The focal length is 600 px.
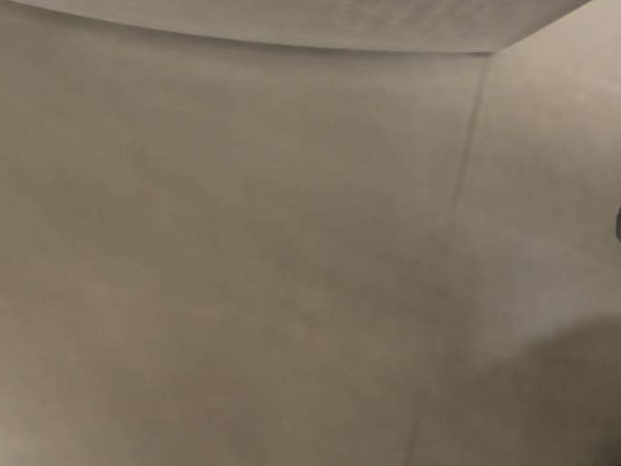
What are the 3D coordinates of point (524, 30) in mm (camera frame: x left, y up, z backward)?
(-148, 141, -421)

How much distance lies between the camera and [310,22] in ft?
1.358

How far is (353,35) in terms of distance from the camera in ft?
1.456

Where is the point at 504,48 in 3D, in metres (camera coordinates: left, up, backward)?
(-0.154, 0.148, -0.484)

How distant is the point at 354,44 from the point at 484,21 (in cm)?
11.4

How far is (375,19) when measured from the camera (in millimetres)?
394

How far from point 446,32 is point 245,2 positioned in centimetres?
14.7

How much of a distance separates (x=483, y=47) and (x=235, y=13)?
202mm

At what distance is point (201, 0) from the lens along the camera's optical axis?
0.380 meters

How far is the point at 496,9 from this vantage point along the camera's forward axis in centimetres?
36.6

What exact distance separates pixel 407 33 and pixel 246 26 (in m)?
0.118

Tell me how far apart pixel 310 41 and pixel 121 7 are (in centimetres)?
14.7

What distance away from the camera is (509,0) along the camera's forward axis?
346 mm

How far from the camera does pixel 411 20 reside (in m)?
0.394

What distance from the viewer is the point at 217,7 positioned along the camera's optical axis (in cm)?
39.5

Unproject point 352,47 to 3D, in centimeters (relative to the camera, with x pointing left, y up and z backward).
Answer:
(-3.4, 15.1, -48.7)

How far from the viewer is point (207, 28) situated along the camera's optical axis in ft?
1.516
